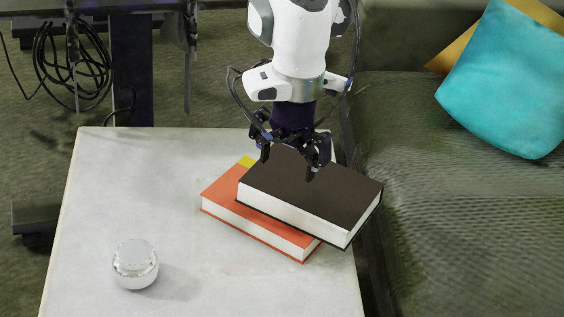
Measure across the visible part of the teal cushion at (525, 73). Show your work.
True size ≈ 29.4 cm
Endpoints: (487, 142), (551, 30)
Apparent size = √((551 − 487)² + (142 − 30)²) = 129 px
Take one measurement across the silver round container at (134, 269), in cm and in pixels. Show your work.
True size ≈ 7.7 cm
Endpoints: (113, 272), (158, 267)
Apparent size = √((158 − 113)² + (272 − 267)²) = 45 px
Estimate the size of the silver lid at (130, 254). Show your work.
True size ≈ 6.3 cm
Endpoints: (116, 254), (153, 254)
Apparent size = 153 − 116 = 37 px
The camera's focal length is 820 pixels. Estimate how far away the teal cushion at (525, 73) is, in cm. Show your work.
Distance from the camera = focal length × true size / apparent size = 820 × 29.4 / 129 = 186.9 cm
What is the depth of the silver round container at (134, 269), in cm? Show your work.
Distance from the camera = focal length × true size / apparent size = 820 × 7.7 / 45 = 140.3 cm
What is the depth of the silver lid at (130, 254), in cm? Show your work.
Distance from the camera = focal length × true size / apparent size = 820 × 6.3 / 37 = 139.6 cm
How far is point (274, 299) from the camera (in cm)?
145.7
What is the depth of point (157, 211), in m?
1.603
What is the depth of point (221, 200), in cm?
158.5
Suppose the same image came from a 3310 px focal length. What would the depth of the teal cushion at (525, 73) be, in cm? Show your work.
Distance from the camera = focal length × true size / apparent size = 3310 × 29.4 / 129 = 754.4 cm
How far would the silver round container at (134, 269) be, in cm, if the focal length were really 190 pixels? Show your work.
Distance from the camera = focal length × true size / apparent size = 190 × 7.7 / 45 = 32.5 cm
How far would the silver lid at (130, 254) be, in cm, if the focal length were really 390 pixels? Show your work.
Distance from the camera = focal length × true size / apparent size = 390 × 6.3 / 37 = 66.4 cm
